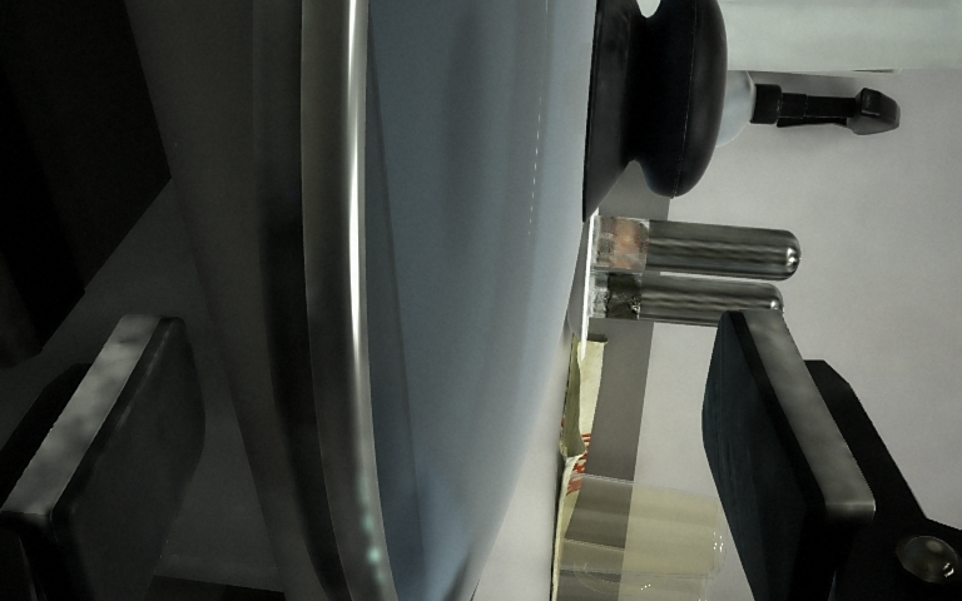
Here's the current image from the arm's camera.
Looking at this frame, should the TCP go left to align with the spot at [288, 531]? Return JSON.
Answer:
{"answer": true}
Please say whether the spot at [211, 177] lies to the right of the robot's hand. Return JSON.
Answer:
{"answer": false}
How far is the spot at [605, 163] from my fingertips (cm)? Return JSON.
Answer:
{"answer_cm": 7.8}
Using the camera on my hand, how far up or down is the spot at [288, 531] from where I point (cm)? Return JSON. Count up as positive.
Answer:
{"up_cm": -9.8}
Along the line the hand is pointing, how far ahead of the fingertips does the spot at [211, 177] lie (cm)? Return JSON.
Answer:
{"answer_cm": 4.6}
